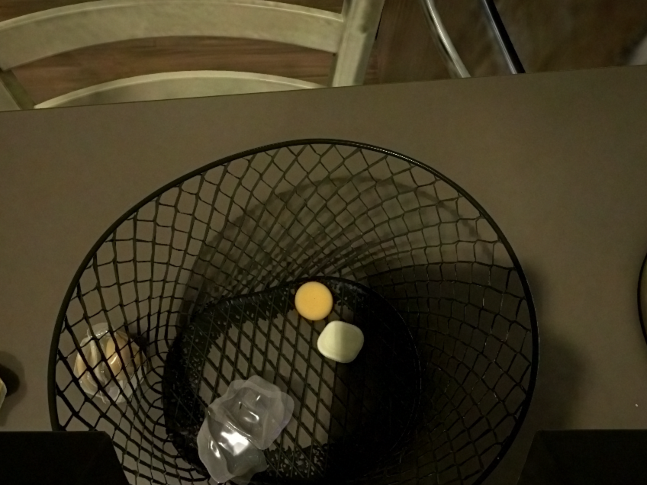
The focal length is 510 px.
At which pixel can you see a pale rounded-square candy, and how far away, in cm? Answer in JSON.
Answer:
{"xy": [342, 335], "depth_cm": 30.3}

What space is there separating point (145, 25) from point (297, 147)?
304mm

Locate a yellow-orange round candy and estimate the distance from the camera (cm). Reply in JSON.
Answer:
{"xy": [309, 294], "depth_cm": 31.5}

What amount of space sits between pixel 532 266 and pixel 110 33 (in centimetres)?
49.1

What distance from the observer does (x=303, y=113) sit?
0.388 metres

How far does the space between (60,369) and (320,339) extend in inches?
5.99

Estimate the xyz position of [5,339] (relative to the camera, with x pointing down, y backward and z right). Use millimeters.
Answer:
(58, -301, -188)

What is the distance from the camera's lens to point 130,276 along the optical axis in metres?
0.323

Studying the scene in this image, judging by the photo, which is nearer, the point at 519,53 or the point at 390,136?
the point at 390,136

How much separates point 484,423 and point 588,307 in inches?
4.23

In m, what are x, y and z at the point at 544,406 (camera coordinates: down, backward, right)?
(0.098, -0.307, 0.132)

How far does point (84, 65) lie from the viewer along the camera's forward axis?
1.552 m

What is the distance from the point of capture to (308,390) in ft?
0.987

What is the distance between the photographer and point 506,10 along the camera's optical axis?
74.9 centimetres

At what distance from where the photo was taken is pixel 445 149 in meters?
0.383

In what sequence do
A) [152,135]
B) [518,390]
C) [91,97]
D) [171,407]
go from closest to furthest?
[171,407], [518,390], [152,135], [91,97]

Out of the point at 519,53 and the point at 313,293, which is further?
the point at 519,53

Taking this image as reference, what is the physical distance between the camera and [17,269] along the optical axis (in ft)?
1.049

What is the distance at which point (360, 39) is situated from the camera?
55.4 centimetres

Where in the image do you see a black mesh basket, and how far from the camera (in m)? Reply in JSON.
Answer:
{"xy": [205, 319], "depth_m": 0.311}

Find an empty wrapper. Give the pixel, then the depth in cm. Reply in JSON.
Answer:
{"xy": [237, 428], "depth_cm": 28.1}
